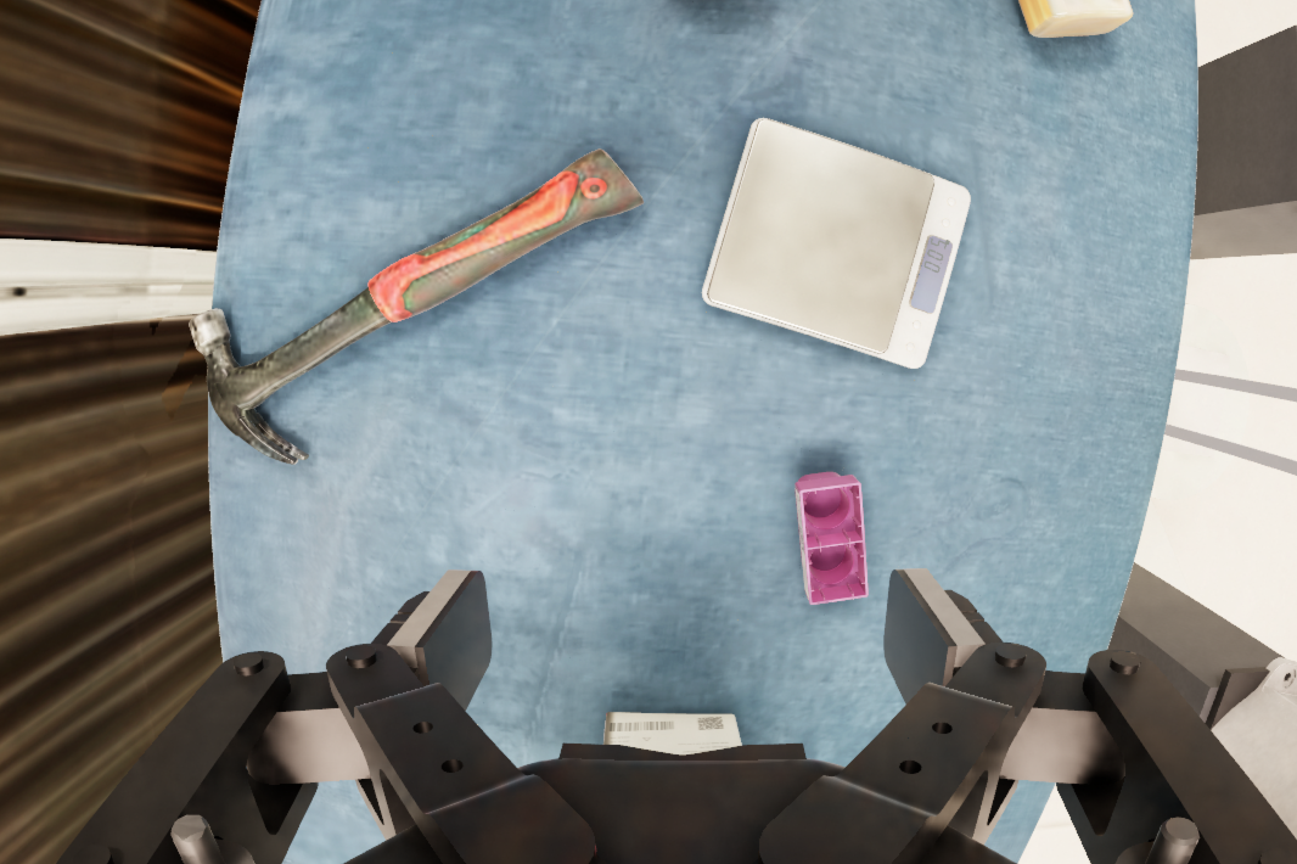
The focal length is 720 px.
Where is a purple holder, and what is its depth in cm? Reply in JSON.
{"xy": [820, 520], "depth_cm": 38.7}
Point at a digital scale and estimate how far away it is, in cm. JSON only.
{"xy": [806, 230], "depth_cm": 35.0}
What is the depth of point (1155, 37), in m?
0.34
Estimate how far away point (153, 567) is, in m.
0.46
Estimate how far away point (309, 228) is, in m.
0.37
